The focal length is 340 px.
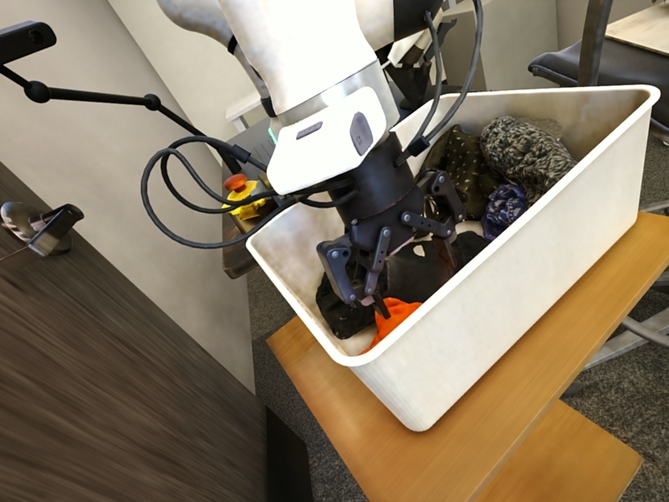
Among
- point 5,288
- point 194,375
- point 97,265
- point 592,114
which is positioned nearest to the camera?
point 592,114

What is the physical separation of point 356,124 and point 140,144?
5.612 ft

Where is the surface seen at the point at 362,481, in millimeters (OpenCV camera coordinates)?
(27, 223, 327)

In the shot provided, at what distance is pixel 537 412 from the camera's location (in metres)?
0.304

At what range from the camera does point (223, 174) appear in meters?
1.093

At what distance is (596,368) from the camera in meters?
0.922

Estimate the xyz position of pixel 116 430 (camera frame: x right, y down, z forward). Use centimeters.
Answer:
(-33.5, 27.6, 52.2)

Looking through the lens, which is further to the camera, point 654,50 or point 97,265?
point 97,265

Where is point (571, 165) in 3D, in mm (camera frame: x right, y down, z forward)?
(252, -91, 361)

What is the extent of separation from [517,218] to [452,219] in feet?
0.464

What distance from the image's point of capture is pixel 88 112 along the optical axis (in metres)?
1.281

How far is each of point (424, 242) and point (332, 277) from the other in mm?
264

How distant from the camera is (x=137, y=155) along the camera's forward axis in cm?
149.7

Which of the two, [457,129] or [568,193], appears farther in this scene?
[457,129]

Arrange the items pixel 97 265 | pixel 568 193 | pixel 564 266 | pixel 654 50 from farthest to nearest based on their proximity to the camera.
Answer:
1. pixel 97 265
2. pixel 654 50
3. pixel 564 266
4. pixel 568 193

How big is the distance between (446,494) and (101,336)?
22.69 inches

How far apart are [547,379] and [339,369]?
228mm

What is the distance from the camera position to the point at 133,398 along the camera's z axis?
1.902 ft

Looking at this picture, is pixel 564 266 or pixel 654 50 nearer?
pixel 564 266

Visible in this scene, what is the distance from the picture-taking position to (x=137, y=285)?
100.3 centimetres

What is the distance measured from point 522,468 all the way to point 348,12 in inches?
38.63

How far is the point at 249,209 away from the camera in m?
0.612

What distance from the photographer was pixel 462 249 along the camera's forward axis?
47.5 cm
